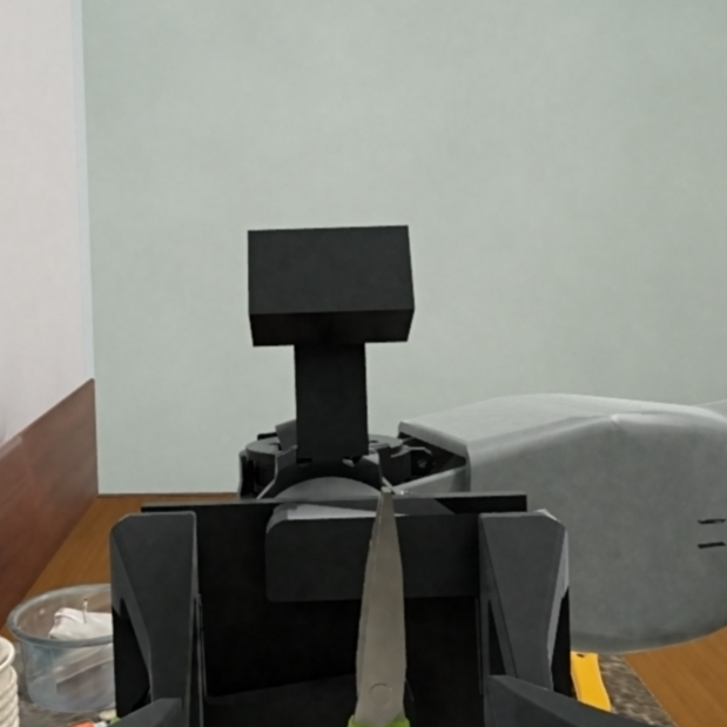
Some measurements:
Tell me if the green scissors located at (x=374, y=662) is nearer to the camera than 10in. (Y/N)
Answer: Y
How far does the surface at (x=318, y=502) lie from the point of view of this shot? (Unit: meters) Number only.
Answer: 0.262
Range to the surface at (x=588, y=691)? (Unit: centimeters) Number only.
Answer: 60.0
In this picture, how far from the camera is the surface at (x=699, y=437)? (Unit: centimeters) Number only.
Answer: 38.0
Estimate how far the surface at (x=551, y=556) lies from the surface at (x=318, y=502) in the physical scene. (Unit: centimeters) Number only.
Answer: 6.6
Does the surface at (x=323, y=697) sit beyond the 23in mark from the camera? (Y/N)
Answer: N
